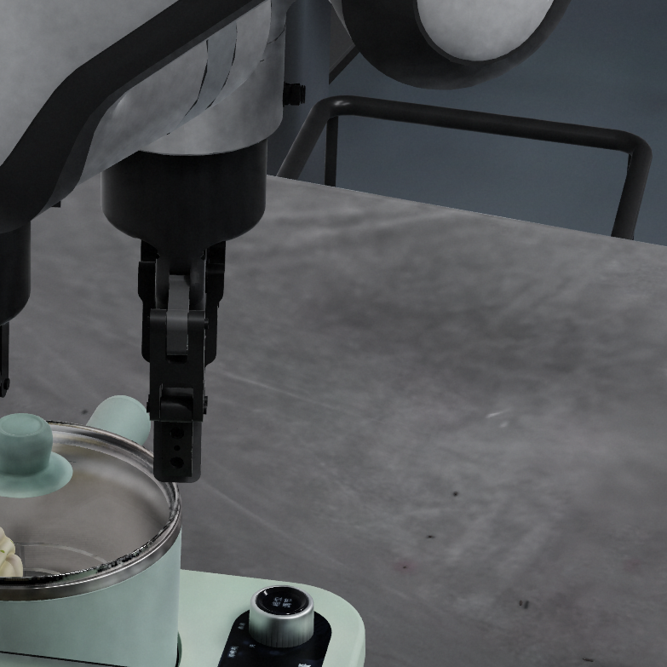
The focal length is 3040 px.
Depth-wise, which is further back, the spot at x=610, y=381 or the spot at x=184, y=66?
The spot at x=610, y=381
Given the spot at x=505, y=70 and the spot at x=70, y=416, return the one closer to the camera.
The spot at x=505, y=70
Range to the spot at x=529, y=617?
1.69 meters
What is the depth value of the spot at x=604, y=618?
1.69 meters
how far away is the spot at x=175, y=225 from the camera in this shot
1.35 meters
